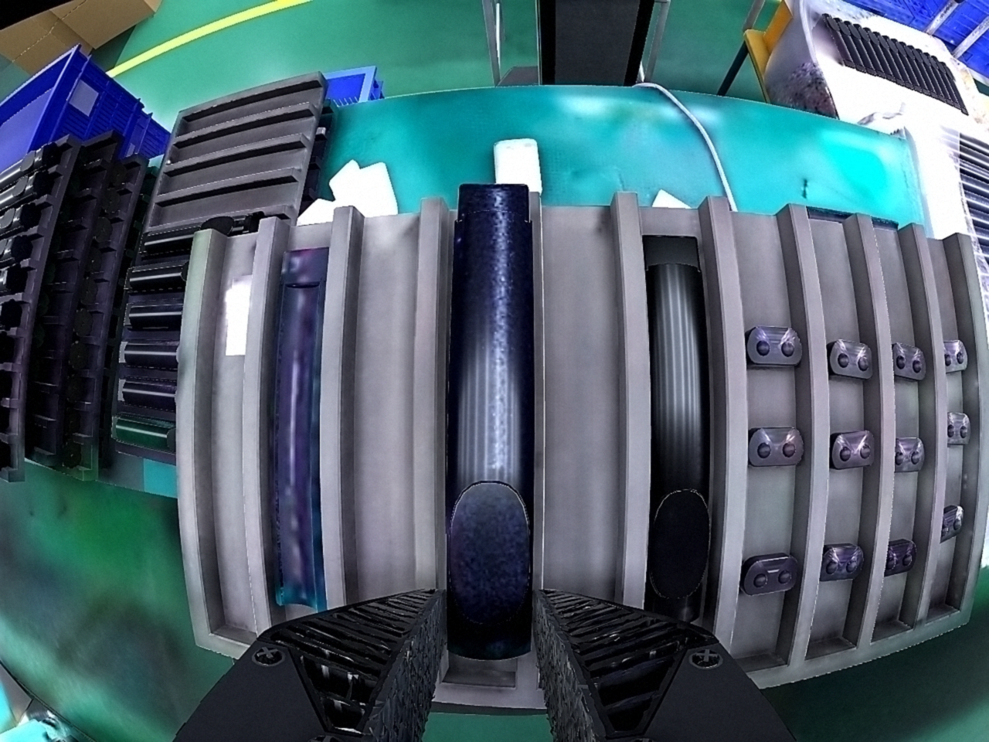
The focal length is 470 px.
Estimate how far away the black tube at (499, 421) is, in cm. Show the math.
True span ≈ 2.2 cm
Opposite edges: (447, 421), (534, 422)
Span in pixels = sqrt((534 - 447)^2 + (422 - 421)^2) = 87 px
Distance = focal length * true span / span in pixels = 470 * 2.2 / 87 = 11.9 cm
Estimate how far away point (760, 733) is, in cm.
3.9
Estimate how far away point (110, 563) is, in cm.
36.5
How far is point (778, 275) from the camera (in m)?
0.143
